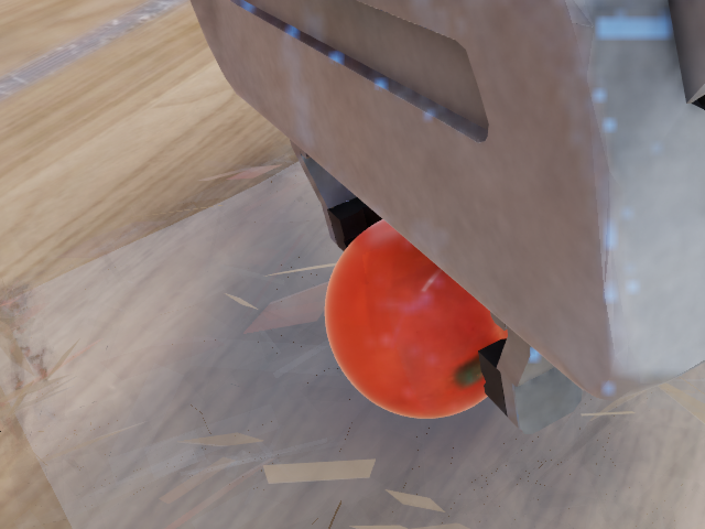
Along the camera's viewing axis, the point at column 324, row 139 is 197 millimetres out.
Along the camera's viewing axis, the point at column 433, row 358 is 207 millimetres out.
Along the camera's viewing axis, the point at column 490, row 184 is 127 millimetres out.
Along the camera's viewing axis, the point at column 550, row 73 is 100 millimetres out.
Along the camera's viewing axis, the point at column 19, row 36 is 455 millimetres out.
